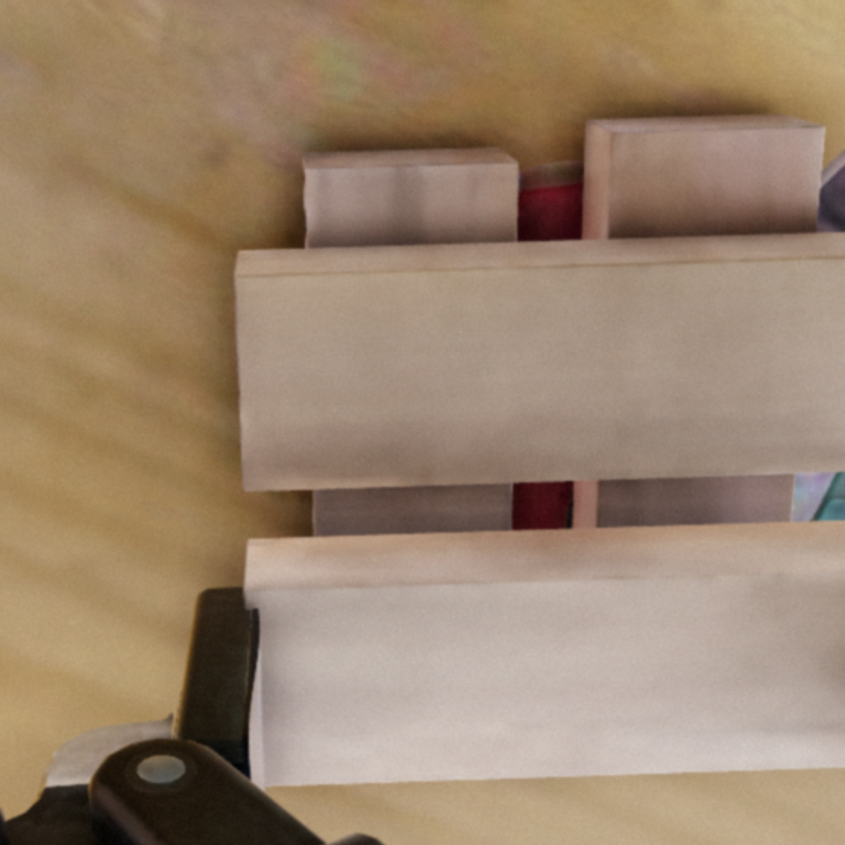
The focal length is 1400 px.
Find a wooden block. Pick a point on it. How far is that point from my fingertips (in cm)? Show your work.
Where the fingertips would meet: pixel (559, 620), depth ≈ 17.1 cm
Wooden block: pixel (777, 687), depth ≈ 15.5 cm
Forward = object depth - fingertip depth = 15.5 - 17.1 = -1.6 cm
Right of the fingertips ≈ 2.1 cm
Down from the fingertips ≈ 0.5 cm
Total distance = √(forward² + right² + down²) = √((-1.6)² + 2.1² + 0.5²) = 2.7 cm
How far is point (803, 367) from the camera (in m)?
0.15
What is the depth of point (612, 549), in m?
0.16
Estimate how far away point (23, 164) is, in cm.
17.3
